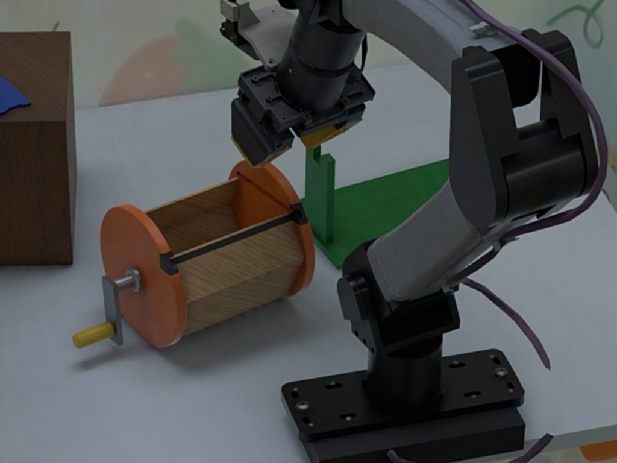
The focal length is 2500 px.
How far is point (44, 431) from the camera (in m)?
2.107
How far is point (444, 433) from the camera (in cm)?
208.1
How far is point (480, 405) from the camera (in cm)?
210.0
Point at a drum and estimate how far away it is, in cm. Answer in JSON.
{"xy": [259, 256], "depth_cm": 217.4}
